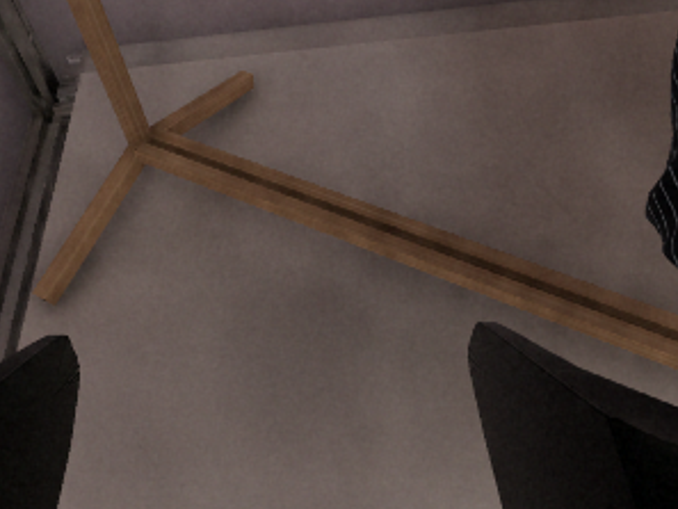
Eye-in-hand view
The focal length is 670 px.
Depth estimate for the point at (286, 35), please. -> 690mm
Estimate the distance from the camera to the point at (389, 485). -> 396mm
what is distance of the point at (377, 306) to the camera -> 478mm
